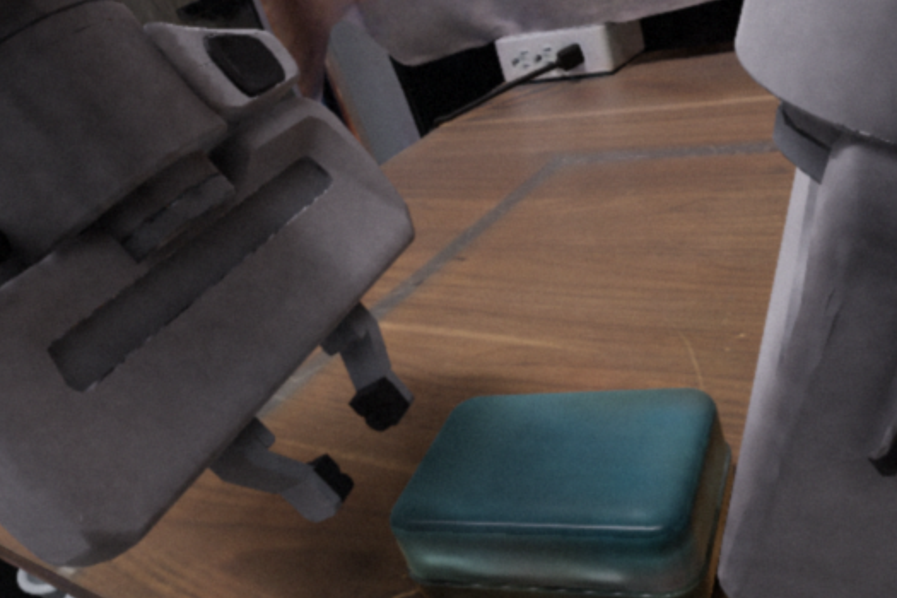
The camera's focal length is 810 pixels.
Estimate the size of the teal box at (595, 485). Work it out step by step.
True span ≈ 11.2 cm
Edge pixels: (411, 475), (719, 492)
Span in the image = sqrt((719 - 411)^2 + (492 - 475)^2) = 308 px
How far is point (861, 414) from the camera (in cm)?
12.4
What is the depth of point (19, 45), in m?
0.222
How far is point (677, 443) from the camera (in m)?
0.276
